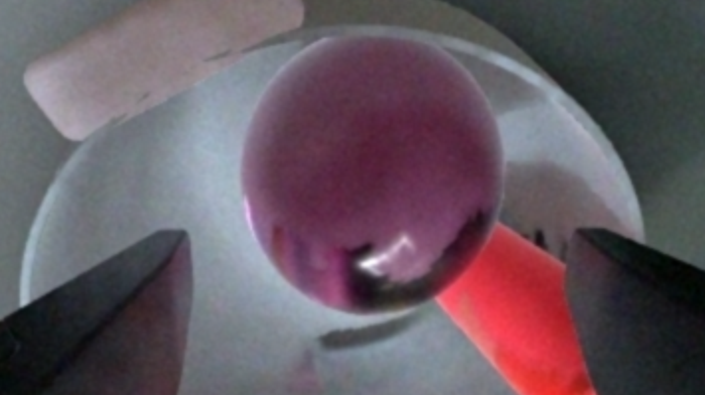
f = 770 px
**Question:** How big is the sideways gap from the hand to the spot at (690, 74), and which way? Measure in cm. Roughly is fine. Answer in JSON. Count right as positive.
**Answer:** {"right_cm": 8}

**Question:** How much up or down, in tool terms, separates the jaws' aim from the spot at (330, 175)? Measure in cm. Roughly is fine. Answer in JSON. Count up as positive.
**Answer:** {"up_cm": 1}

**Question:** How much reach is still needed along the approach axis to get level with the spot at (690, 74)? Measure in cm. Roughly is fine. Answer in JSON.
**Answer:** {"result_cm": 9}

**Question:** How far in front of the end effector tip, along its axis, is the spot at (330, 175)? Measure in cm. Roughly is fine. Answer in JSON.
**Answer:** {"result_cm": 1}

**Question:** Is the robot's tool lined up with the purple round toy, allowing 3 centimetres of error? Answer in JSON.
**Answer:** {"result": true}

